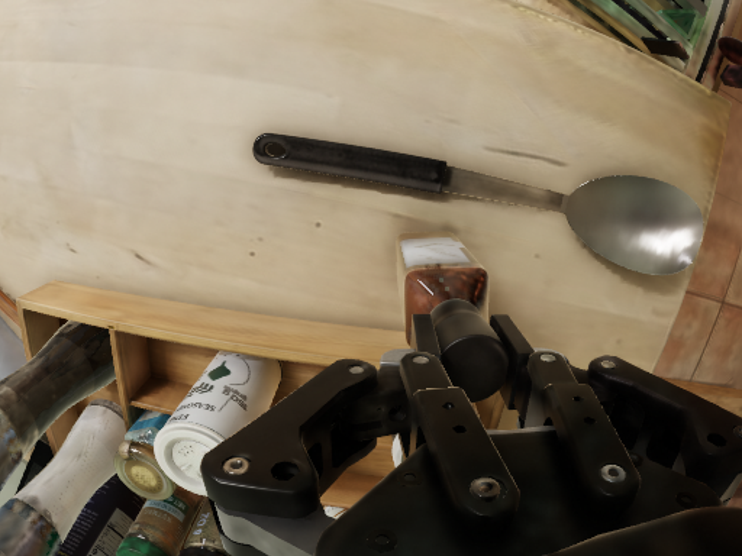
Q: Which way should you move, and how far in each direction, so you point directly at the brown bottle near (438, 293) in cm?
A: Left by 0.7 centimetres; up by 1.3 centimetres
Q: Which one is the hand closer to, the dark pepper grinder near (71, 365) or the black handled spoon near (641, 216)?
A: The black handled spoon
Q: How far forward along the approach axis does the brown bottle near (438, 293) sit relative to the gripper's fingertips in cm?
A: Approx. 1.5 centimetres
